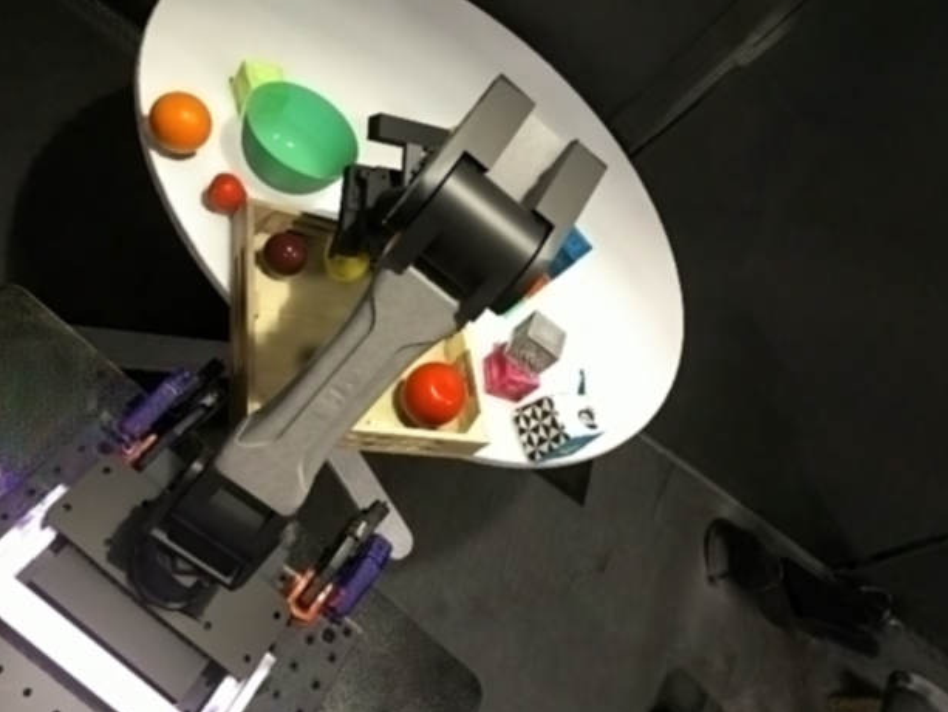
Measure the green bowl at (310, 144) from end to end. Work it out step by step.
True size ≈ 15.1 cm
Endpoints: (249, 95), (335, 181)
Size in the image = √((335 − 249)² + (181 − 95)²) = 122 px
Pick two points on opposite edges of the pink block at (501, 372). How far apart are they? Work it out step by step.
True size ≈ 7.7 cm
Endpoints: (485, 356), (525, 396)
Size in the image = √((525 − 485)² + (396 − 356)²) = 57 px
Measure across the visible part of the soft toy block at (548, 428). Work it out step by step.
True size ≈ 11.2 cm
Endpoints: (522, 445), (593, 401)
Size in the image = √((593 − 522)² + (445 − 401)²) = 84 px
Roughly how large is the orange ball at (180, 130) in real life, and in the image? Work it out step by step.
True size ≈ 7.1 cm
Endpoints: (180, 91), (180, 153)
Size in the image = 153 − 91 = 62 px
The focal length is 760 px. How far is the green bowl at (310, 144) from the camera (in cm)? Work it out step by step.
Depth = focal length × true size ÷ size in the image = 760 × 15.1 ÷ 122 = 94.1 cm
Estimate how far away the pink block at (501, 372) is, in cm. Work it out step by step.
Depth = focal length × true size ÷ size in the image = 760 × 7.7 ÷ 57 = 102.7 cm
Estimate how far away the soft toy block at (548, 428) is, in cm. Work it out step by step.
Depth = focal length × true size ÷ size in the image = 760 × 11.2 ÷ 84 = 101.3 cm
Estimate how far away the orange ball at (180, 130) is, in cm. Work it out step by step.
Depth = focal length × true size ÷ size in the image = 760 × 7.1 ÷ 62 = 87.0 cm
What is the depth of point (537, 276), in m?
0.438
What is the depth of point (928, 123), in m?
1.477
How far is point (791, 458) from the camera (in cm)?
220.8
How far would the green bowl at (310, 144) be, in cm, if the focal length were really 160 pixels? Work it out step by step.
Depth = focal length × true size ÷ size in the image = 160 × 15.1 ÷ 122 = 19.8 cm
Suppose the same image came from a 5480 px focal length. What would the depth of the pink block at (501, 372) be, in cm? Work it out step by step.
Depth = focal length × true size ÷ size in the image = 5480 × 7.7 ÷ 57 = 740.3 cm
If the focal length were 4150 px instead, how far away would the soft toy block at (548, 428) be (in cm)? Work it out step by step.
Depth = focal length × true size ÷ size in the image = 4150 × 11.2 ÷ 84 = 553.3 cm
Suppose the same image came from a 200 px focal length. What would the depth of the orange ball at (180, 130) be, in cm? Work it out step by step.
Depth = focal length × true size ÷ size in the image = 200 × 7.1 ÷ 62 = 22.9 cm
